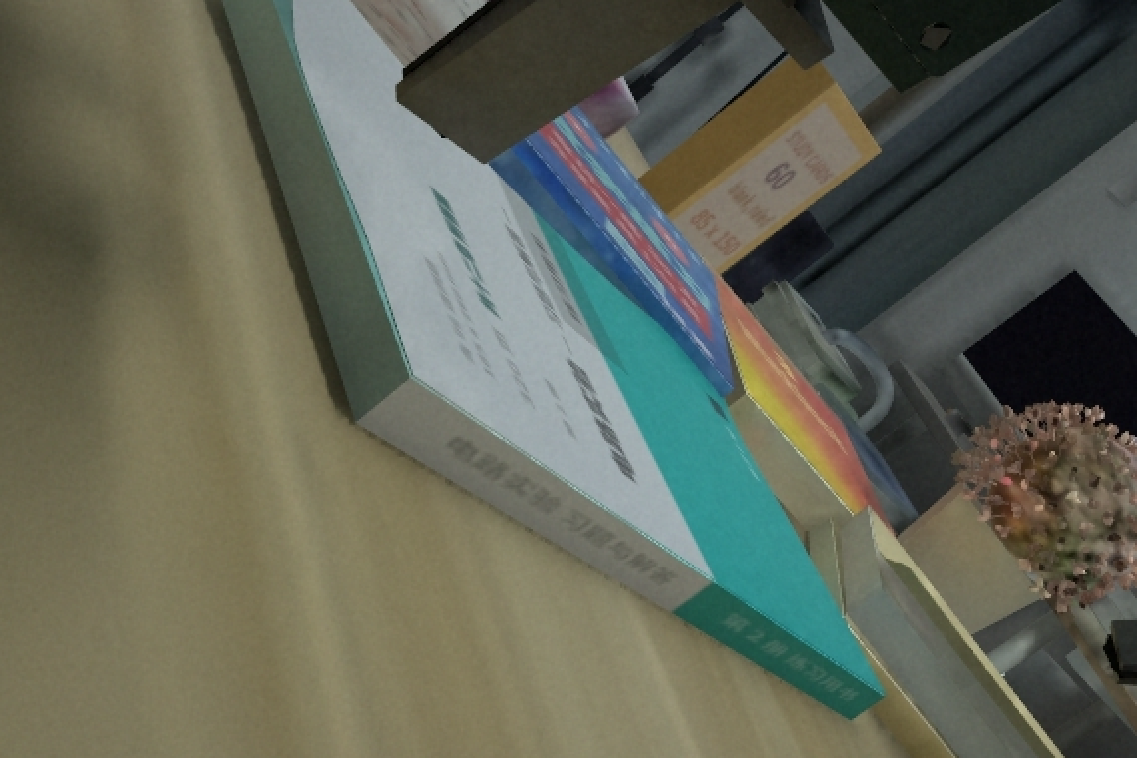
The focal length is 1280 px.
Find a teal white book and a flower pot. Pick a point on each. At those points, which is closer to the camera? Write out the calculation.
Teal white book: at (649, 449), depth ≈ 41.8 cm
Flower pot: at (1024, 535), depth ≈ 70.9 cm
Compare the depths: 41.8 < 70.9
Closer: teal white book
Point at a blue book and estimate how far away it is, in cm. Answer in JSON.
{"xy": [611, 224], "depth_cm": 57.5}
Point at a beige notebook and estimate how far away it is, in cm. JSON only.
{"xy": [968, 721], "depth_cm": 54.1}
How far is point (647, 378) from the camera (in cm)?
48.3
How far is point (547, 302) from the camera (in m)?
0.427
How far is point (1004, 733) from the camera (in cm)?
56.6
